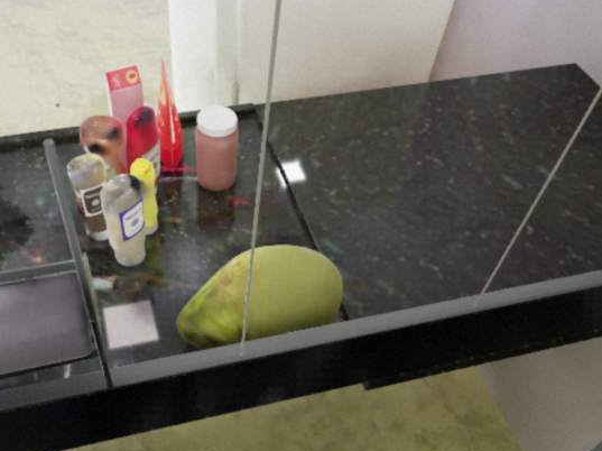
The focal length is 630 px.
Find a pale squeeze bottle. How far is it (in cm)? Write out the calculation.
Pixel: (126, 228)
Edge pixels: (104, 218), (143, 214)
Apparent span = sqrt((143 - 104)**2 + (218 - 214)**2) = 39 px
Real span ~ 6.0 cm
Distance = focal length * real span / apparent span = 630 * 6.0 / 39 = 96.9 cm
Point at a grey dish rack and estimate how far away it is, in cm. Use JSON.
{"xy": [88, 295], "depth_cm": 59.4}
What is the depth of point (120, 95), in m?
1.033
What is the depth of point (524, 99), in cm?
131.1
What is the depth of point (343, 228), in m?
1.060
